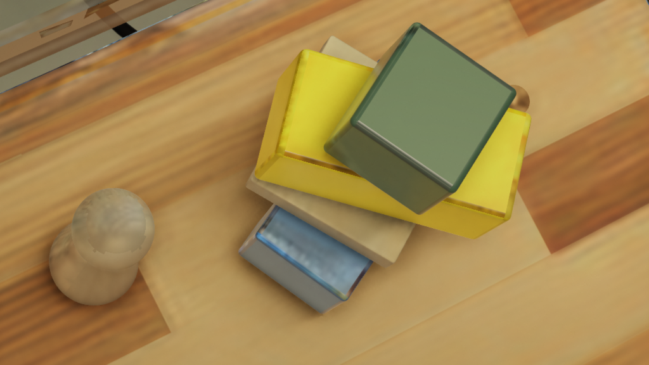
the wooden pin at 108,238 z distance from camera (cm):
40.6
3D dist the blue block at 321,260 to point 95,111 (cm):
7.7
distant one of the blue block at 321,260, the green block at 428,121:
blue block
